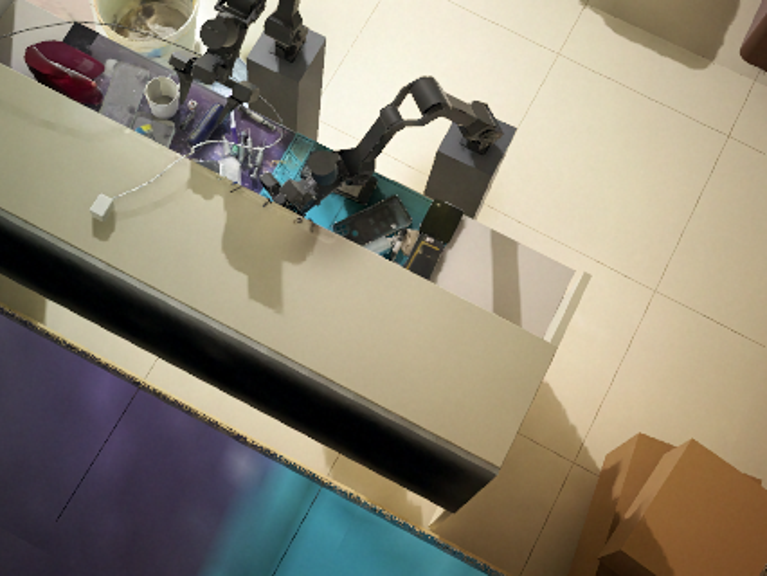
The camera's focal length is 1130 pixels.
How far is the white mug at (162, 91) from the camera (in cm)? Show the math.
Actual span ≈ 9.1 cm
Edges: (162, 77), (162, 118)
Span in pixels = 118 - 77 = 41 px
Distance = focal length × actual span / span in pixels = 1130 × 9.1 / 41 = 250.8 cm
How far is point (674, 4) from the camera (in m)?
3.612
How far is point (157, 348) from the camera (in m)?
2.684
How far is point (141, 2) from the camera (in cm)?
352.7
